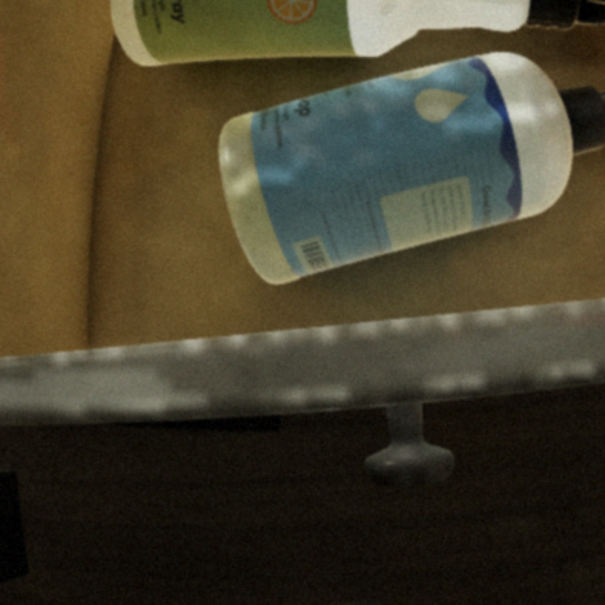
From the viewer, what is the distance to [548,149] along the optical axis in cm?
17.7

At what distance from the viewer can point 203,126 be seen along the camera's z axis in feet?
0.907

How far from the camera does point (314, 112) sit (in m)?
0.192

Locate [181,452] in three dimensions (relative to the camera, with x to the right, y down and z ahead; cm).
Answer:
(-22.9, 27.2, 102.9)

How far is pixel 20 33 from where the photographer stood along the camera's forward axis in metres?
0.223

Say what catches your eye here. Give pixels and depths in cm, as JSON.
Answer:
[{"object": "hand soap bottle", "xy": [435, 120], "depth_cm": 18.0}]

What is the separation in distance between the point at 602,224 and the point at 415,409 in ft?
0.403

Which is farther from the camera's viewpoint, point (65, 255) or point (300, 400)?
point (65, 255)

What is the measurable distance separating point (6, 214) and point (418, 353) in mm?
187

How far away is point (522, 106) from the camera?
17.4 centimetres

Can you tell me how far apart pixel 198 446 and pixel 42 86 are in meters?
0.862

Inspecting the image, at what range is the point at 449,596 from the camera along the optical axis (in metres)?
0.868

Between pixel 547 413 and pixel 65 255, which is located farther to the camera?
pixel 547 413

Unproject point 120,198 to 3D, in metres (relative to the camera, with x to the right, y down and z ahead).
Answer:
(-0.094, -0.052, 0.281)

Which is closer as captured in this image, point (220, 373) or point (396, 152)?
point (220, 373)

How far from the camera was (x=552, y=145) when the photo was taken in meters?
0.177

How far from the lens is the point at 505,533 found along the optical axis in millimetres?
864

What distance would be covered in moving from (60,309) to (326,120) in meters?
0.150
